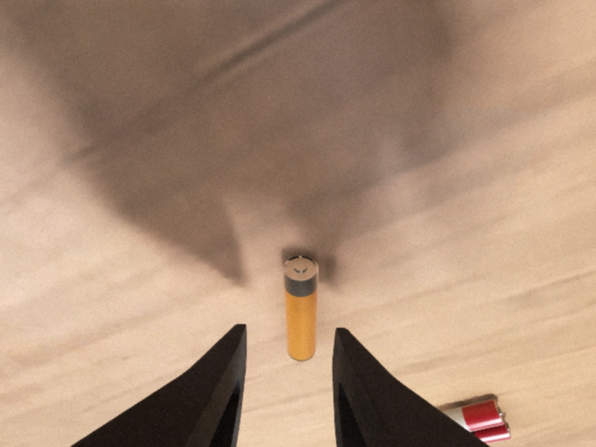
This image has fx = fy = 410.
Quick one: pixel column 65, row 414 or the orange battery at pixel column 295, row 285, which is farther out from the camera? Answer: pixel column 65, row 414
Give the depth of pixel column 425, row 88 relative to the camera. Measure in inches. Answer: approx. 3.4 inches
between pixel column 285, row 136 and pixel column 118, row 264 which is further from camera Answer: pixel column 118, row 264
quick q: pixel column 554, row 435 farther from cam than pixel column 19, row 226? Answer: yes
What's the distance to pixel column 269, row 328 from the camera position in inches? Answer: approx. 5.8 inches
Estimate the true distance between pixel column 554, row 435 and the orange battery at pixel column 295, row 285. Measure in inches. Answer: approx. 7.3 inches
